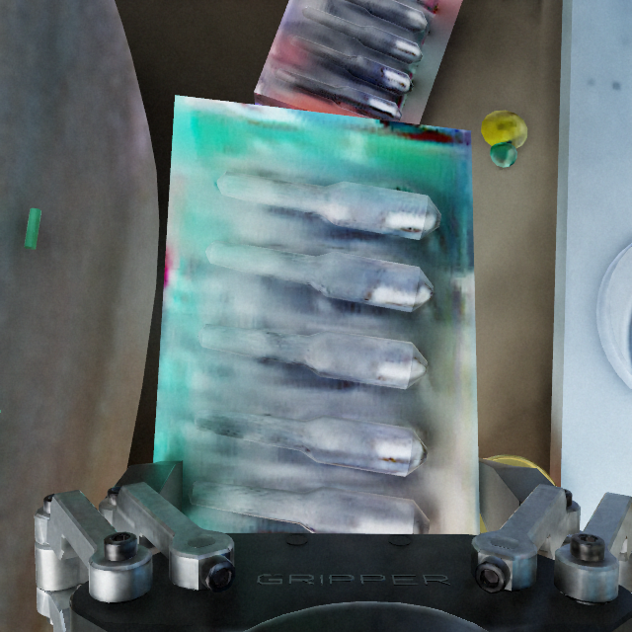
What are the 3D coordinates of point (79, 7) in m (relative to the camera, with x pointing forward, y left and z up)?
(0.247, 0.084, 0.110)

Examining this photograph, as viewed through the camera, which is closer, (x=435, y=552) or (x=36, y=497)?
(x=435, y=552)

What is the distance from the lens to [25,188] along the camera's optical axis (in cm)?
21.2

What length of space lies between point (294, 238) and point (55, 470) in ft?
0.379

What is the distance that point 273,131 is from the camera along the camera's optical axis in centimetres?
21.2

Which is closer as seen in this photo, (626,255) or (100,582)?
(100,582)

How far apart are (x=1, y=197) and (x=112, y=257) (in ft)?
0.224

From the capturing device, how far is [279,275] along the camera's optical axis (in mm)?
204

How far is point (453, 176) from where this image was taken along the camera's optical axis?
21.5 centimetres

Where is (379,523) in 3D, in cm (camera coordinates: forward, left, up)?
(19.2, -1.8, -5.8)

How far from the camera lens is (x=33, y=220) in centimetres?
20.6

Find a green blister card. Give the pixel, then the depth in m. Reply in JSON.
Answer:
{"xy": [361, 336], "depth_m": 0.202}

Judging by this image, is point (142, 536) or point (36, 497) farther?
point (36, 497)

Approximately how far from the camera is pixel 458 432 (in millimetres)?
205

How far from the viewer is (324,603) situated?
11.1 centimetres

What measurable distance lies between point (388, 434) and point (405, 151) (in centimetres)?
8.7

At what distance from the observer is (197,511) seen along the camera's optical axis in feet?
0.650
